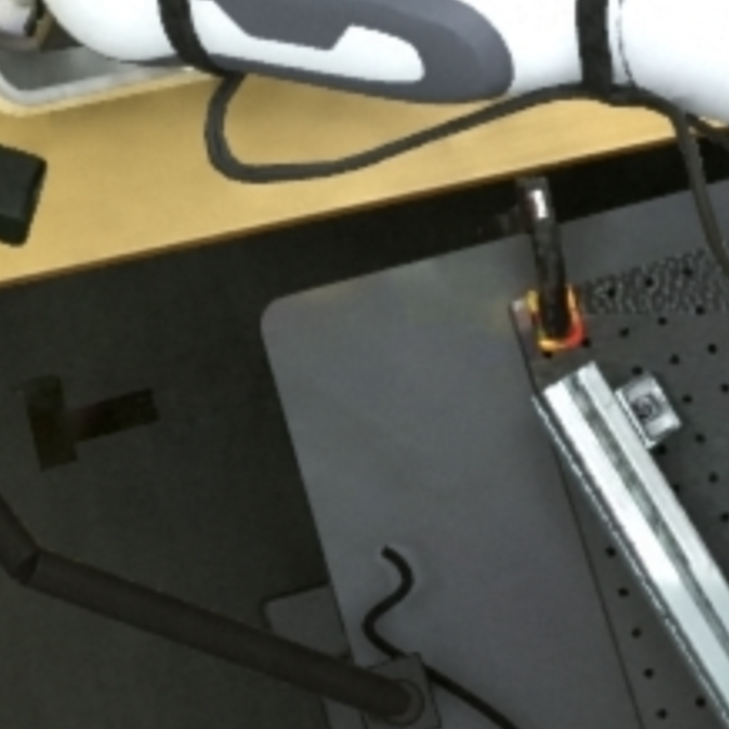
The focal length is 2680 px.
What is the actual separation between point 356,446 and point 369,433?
12mm

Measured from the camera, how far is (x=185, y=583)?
2373 millimetres

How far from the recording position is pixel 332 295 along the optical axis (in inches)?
65.67

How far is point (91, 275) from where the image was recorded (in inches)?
94.41

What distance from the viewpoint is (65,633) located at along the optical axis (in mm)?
2352

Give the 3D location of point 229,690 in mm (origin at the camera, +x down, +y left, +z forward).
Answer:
(285, 119, 2366)

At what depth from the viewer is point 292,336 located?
1.66 metres

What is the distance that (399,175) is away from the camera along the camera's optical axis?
168.6cm

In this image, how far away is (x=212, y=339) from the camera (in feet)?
7.89

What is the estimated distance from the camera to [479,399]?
5.490ft

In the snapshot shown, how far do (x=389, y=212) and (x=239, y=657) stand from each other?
3.229 ft

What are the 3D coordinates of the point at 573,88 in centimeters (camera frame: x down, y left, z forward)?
(-11.5, -8.7, 111.3)

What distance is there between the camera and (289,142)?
167.9 cm

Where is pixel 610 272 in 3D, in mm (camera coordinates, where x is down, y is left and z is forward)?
(-58, -155, 1697)
